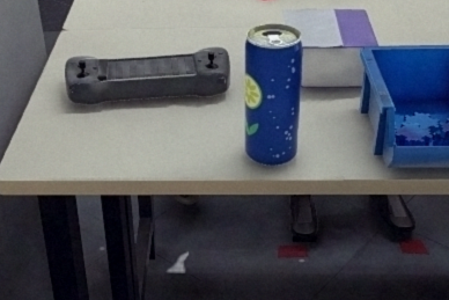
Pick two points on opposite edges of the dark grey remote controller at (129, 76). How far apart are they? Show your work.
Actual span ≈ 20.7 cm
Opposite edges: (64, 81), (230, 70)
Span in pixels = sqrt((230 - 64)^2 + (81 - 70)^2) = 166 px
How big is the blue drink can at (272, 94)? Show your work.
Actual span ≈ 15.0 cm
Opposite edges: (271, 165), (274, 24)
Span in pixels = sqrt((274 - 271)^2 + (165 - 24)^2) = 141 px
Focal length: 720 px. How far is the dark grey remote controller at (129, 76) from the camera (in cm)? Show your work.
Distance = focal length * actual span / span in pixels = 720 * 20.7 / 166 = 89.8 cm
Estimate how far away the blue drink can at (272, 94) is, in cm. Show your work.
Distance = focal length * actual span / span in pixels = 720 * 15.0 / 141 = 76.6 cm
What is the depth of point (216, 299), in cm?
166.4
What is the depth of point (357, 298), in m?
1.649
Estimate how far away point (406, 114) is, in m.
0.858
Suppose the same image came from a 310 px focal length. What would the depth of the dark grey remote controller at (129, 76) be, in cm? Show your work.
Distance = focal length * actual span / span in pixels = 310 * 20.7 / 166 = 38.7 cm
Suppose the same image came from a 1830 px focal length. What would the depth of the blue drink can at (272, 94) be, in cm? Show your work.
Distance = focal length * actual span / span in pixels = 1830 * 15.0 / 141 = 194.7 cm
